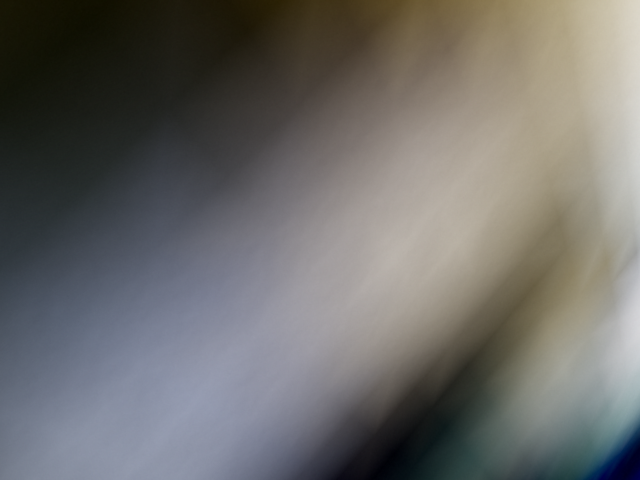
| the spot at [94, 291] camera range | 11 cm. |
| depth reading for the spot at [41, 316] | 10 cm. |
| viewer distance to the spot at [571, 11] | 16 cm. |
